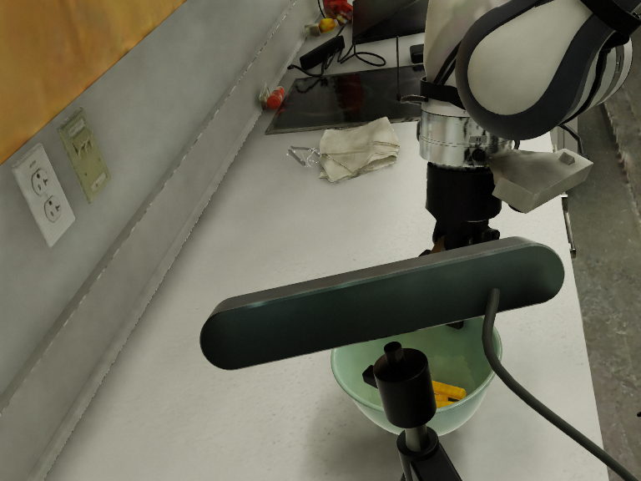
Prompt: Estimate how far from the lens the power brick located at (337,46) is.
A: 184 centimeters
B: 121 centimeters
C: 79 centimeters
D: 52 centimeters
Response: A

Prompt: Please tell me whether the beige folded cloth located at (369,148) or the red block located at (340,13) is farther from the camera.
A: the beige folded cloth
B: the red block
Response: B

Prompt: Let me know the depth of point (137,328).
A: 162 centimeters
B: 102 centimeters
Response: B

Prompt: Compute the depth of point (426,314) in camera coordinates.
A: 33 centimeters
B: 8 centimeters
C: 4 centimeters
D: 16 centimeters
Response: A

Prompt: Could you work out the distance between the red block located at (340,13) and point (381,201)?
A: 35 centimeters
B: 100 centimeters
C: 59 centimeters
D: 169 centimeters
Response: B

Prompt: How far back from the lens is point (266,474)?
A: 35 centimeters
B: 76 centimeters
C: 16 centimeters
Response: B

